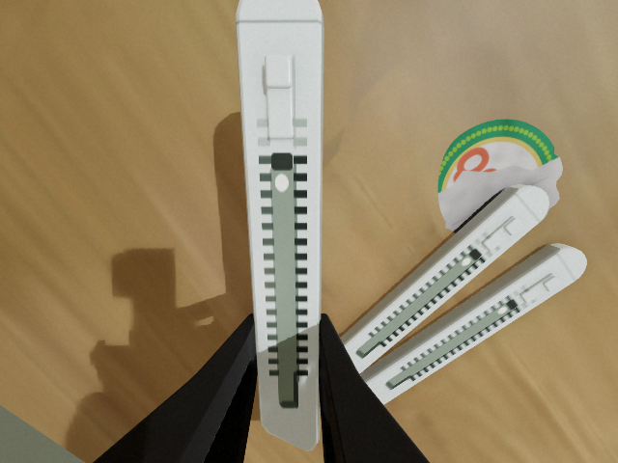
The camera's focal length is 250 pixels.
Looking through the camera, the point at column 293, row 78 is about 2.5 in away.
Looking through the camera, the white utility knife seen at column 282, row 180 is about 2.8 in away.
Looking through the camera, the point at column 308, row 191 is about 2.8 in away.
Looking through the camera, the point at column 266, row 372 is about 3.4 in away.
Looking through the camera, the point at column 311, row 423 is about 3.7 in away.
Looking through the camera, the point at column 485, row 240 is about 5.1 in away.
